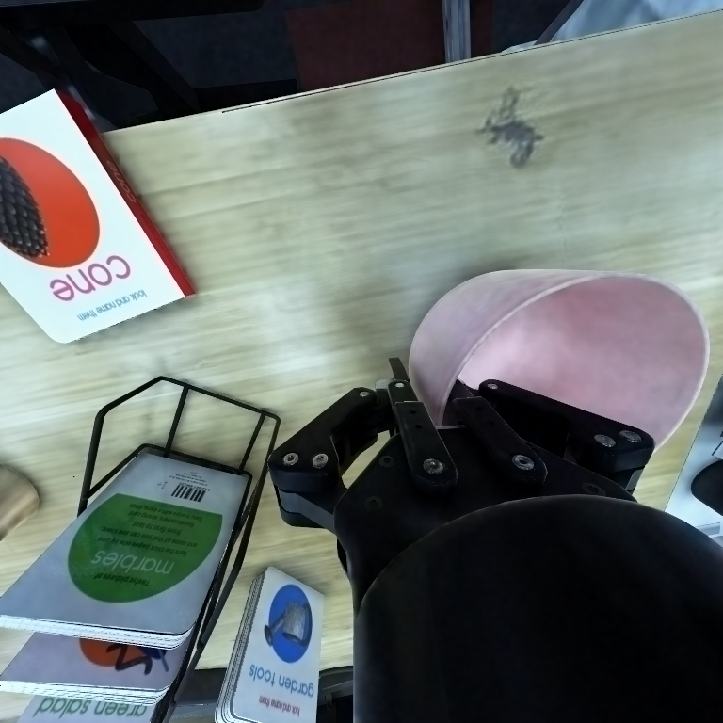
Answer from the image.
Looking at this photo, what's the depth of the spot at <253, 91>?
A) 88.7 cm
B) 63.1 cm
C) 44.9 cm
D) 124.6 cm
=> B
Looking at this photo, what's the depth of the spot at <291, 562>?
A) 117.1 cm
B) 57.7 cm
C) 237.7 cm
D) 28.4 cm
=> D
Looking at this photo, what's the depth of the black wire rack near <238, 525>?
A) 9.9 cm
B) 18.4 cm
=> B
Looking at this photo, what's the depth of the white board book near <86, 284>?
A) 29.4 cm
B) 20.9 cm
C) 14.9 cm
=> C
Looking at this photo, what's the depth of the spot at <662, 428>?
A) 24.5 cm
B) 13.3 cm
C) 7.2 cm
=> B
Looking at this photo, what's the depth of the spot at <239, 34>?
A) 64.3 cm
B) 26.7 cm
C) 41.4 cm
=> A
